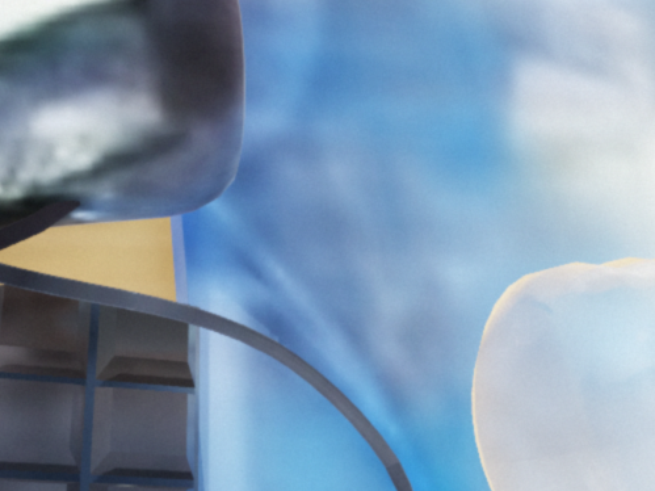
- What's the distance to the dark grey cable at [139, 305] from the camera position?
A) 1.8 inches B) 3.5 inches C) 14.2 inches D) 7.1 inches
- D) 7.1 inches
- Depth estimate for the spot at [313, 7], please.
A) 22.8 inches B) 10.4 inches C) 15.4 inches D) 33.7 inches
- B) 10.4 inches
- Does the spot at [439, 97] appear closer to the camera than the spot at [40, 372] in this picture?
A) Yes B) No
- B) No
